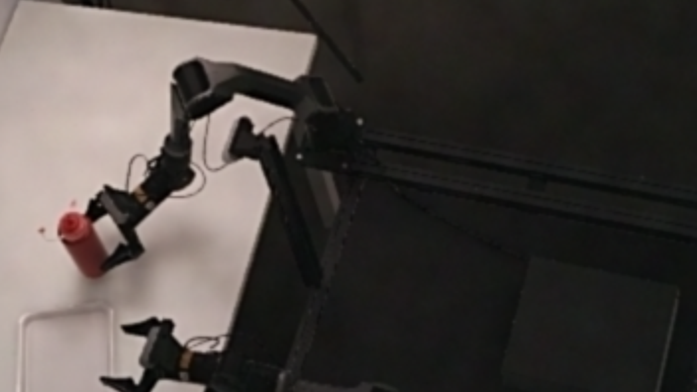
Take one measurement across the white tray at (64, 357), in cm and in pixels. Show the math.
Physical size ≈ 19.3 cm
Edge pixels: (17, 370), (114, 370)
Size in the image = 114 - 17 = 97 px
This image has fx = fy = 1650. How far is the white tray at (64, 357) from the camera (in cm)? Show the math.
Depth = focal length * physical size / size in the image = 1650 * 19.3 / 97 = 328.3 cm
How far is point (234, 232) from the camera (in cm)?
323.4
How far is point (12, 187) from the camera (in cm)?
341.6
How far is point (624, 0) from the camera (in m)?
4.19
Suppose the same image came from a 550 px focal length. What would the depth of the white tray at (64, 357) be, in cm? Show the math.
Depth = focal length * physical size / size in the image = 550 * 19.3 / 97 = 109.4 cm
